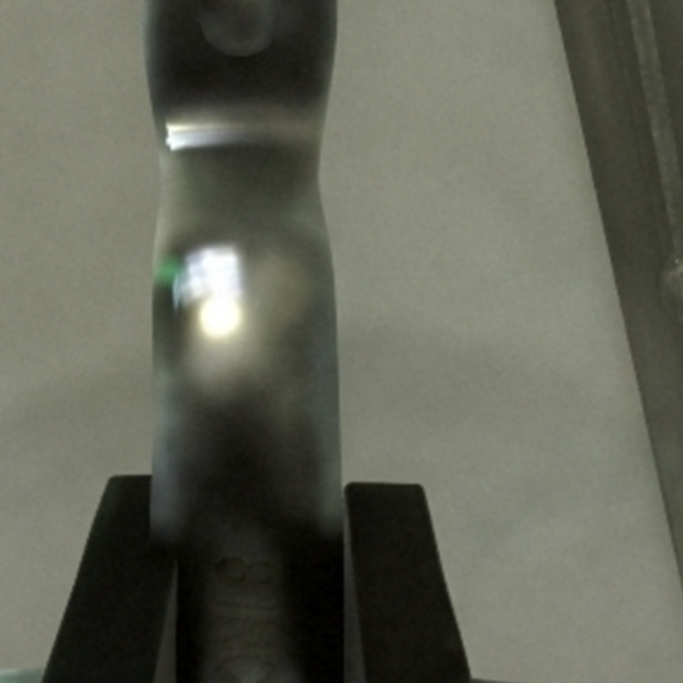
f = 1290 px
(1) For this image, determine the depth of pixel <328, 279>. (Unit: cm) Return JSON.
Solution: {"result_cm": 10.4}
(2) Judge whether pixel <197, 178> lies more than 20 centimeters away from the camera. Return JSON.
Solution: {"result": false}
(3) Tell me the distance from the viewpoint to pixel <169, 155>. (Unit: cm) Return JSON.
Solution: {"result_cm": 11.5}
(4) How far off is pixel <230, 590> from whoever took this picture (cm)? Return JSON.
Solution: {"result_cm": 10.0}
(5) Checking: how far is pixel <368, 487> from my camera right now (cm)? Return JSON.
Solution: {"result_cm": 11.2}
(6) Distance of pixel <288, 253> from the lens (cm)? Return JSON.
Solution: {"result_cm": 10.3}
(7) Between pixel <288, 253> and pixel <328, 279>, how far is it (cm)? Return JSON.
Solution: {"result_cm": 0.4}
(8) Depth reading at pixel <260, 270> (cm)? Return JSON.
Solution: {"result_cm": 10.1}
